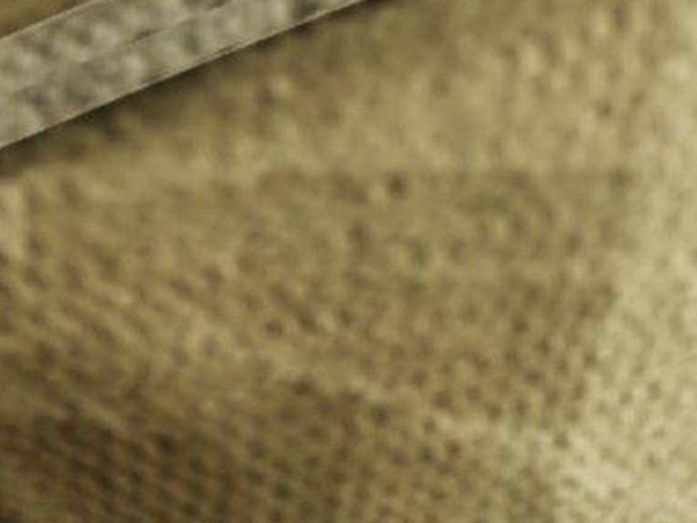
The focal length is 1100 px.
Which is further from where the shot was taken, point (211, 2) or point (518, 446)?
point (518, 446)

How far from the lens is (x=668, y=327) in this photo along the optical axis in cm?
10.2

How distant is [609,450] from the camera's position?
0.11 m

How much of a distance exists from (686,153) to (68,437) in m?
0.06

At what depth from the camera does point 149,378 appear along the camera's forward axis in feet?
0.32

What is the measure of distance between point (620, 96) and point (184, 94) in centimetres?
3.4

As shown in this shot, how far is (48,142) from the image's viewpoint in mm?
83

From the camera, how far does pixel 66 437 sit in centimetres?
10.2

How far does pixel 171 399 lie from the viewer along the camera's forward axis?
9.9 cm

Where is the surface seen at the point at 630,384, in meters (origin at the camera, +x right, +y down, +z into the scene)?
(0.027, 0.012, 0.106)

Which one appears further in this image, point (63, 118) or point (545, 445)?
point (545, 445)

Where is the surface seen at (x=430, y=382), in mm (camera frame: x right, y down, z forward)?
(8, 11, 102)

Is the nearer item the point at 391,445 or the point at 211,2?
the point at 211,2

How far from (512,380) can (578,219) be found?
19 mm

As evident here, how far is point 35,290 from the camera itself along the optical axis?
9.0 centimetres

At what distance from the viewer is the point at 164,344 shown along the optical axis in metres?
0.10

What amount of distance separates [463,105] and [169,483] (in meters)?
0.05

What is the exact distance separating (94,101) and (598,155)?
0.04 metres

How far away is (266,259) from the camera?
9.1 cm

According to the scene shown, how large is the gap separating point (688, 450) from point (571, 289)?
0.095 ft

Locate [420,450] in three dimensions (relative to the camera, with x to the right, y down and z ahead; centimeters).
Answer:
(0.7, 1.9, 10.8)
